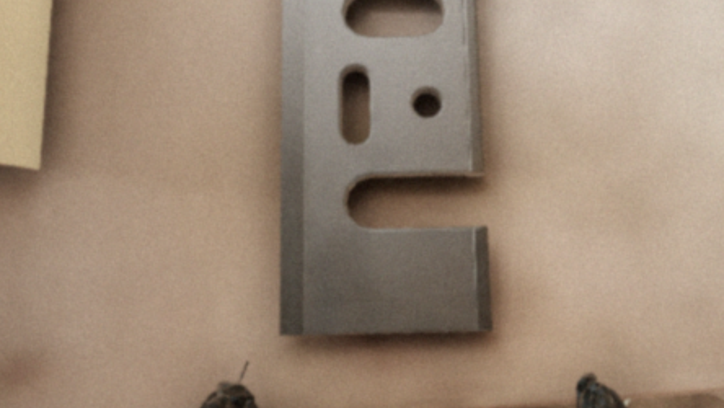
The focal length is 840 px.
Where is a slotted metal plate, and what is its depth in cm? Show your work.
Pixel: (423, 283)
Edges: (282, 39), (479, 35)
Span in the image = √((479 - 282)² + (39 - 35)²) = 197 px
Physical span ≈ 2.9 cm
Distance from the camera = focal length × physical span / span in the image = 840 × 2.9 / 197 = 12.4 cm
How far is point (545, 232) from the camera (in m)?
0.123
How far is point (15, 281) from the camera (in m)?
0.121
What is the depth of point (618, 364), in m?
0.119
